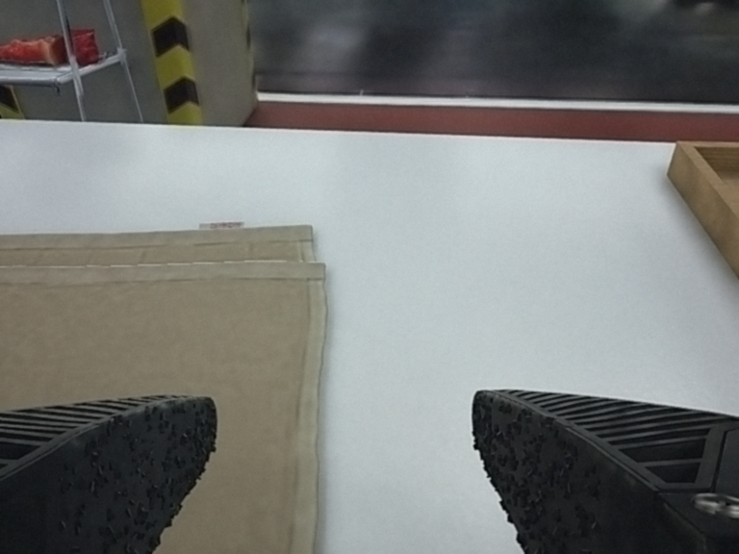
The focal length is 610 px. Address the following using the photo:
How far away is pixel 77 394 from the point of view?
0.836 feet

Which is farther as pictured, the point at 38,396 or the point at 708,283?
the point at 708,283

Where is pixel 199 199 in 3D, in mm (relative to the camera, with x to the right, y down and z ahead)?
(-112, -51, 400)

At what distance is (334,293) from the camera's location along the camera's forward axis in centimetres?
31.6

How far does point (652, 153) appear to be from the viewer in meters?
0.449

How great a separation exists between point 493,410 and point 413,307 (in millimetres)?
196

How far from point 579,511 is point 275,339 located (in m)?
0.219

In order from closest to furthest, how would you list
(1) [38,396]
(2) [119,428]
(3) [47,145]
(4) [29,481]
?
(4) [29,481]
(2) [119,428]
(1) [38,396]
(3) [47,145]

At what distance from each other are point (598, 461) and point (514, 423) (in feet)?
0.095

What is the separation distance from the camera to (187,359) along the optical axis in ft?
0.889

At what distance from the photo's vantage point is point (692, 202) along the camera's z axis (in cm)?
37.9

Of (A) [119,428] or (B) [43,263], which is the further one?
(B) [43,263]

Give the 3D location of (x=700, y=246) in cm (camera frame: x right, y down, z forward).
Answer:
(19.0, -1.7, 34.8)

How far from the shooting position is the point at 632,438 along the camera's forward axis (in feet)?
0.245

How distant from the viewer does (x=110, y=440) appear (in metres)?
0.081

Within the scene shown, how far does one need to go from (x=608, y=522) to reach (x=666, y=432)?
0.017m

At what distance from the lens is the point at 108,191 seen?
410mm
